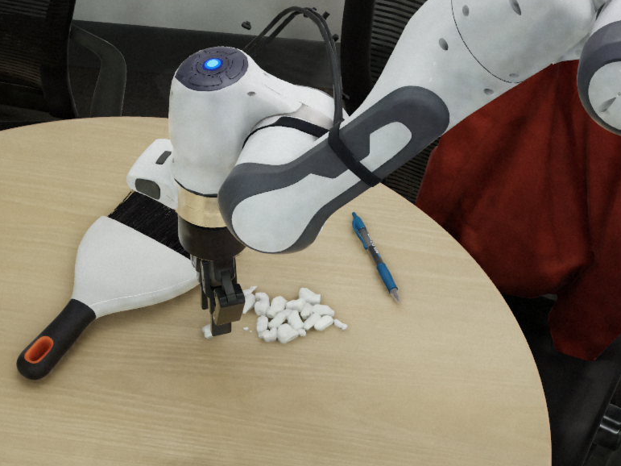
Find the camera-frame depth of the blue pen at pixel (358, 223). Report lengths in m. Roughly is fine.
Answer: Roughly 2.3 m from the viewpoint.
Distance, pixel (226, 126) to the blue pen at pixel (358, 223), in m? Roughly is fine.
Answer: My estimate is 0.4 m.
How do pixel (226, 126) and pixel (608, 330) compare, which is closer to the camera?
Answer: Pixel (226, 126) is closer to the camera.
